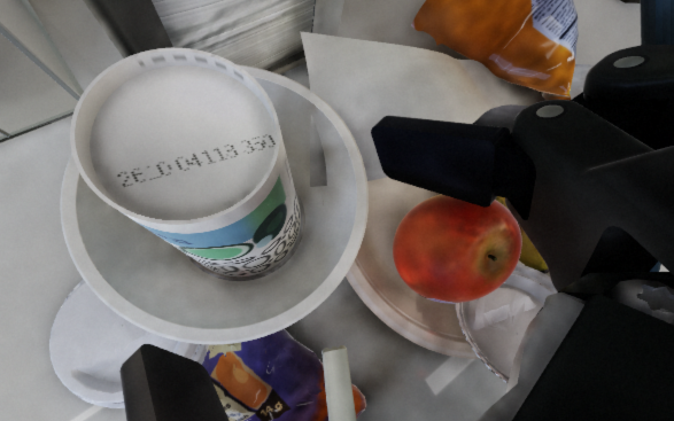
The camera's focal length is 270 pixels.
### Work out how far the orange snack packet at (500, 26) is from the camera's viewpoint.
214 millimetres

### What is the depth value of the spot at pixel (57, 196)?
174 millimetres

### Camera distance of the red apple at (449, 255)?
141 millimetres

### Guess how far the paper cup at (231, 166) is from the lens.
89 millimetres

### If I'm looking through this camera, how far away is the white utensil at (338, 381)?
103 millimetres

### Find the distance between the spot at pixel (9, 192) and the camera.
169 millimetres

